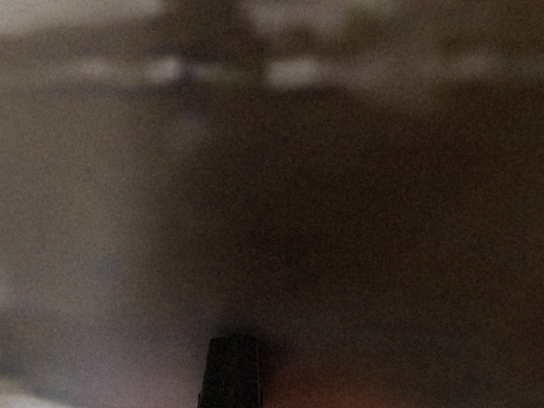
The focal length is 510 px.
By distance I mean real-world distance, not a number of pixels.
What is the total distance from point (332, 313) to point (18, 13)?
95 mm

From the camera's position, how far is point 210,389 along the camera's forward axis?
0.097 m

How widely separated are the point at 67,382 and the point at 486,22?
0.126 m

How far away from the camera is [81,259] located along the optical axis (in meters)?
0.119

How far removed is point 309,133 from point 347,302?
0.040 metres

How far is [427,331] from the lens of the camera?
12.0 cm

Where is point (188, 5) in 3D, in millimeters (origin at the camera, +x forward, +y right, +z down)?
(106, -17, -41)

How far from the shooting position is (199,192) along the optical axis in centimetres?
11.5

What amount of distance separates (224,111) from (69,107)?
3.4 cm

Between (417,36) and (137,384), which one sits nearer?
(417,36)

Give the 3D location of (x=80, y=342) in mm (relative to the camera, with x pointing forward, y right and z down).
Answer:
(124, -47, 34)

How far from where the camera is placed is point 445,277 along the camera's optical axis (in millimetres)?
117

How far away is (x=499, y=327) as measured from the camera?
0.119m

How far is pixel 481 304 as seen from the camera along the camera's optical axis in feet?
0.388

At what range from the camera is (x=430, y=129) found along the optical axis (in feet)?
0.361

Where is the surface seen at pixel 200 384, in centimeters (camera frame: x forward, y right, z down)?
(12.5, -1.8, 4.5)

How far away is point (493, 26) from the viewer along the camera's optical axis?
0.105 meters

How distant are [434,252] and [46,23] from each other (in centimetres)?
9.7

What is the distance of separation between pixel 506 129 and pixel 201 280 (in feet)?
0.242
